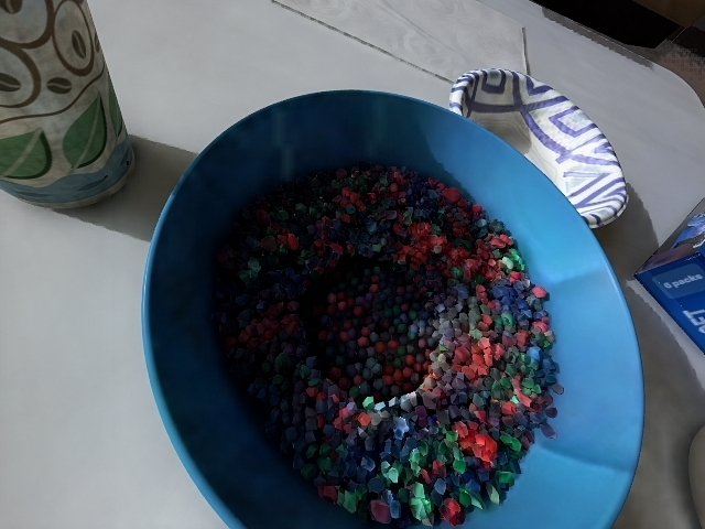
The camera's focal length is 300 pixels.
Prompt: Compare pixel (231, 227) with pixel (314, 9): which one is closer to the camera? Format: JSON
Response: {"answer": "pixel (231, 227)"}

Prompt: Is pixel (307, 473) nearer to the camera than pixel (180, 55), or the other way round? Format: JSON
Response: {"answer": "pixel (307, 473)"}

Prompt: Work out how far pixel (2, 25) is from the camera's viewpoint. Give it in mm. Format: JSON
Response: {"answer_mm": 78}

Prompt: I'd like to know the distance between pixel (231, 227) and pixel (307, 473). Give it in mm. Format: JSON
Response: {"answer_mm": 87}

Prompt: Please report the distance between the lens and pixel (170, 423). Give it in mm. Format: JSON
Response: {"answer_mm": 67}

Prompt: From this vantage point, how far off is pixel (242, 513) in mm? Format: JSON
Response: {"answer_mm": 66}

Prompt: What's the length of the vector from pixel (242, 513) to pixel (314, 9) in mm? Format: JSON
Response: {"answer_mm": 341}

